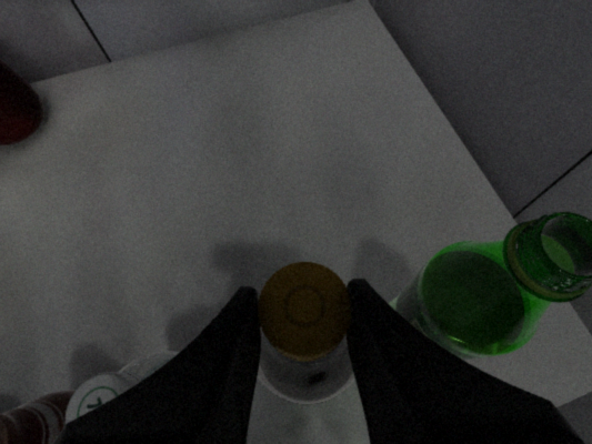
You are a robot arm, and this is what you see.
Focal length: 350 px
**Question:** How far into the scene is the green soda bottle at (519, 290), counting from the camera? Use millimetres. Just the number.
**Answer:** 137

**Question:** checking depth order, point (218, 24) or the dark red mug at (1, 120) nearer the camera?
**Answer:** dark red mug at (1, 120)

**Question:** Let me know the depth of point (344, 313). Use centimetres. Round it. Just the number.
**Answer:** 11

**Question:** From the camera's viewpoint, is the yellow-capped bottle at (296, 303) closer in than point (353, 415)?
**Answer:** Yes

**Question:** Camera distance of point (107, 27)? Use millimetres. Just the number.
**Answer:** 464

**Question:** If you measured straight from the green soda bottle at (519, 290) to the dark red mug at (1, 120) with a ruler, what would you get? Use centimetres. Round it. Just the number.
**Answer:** 52

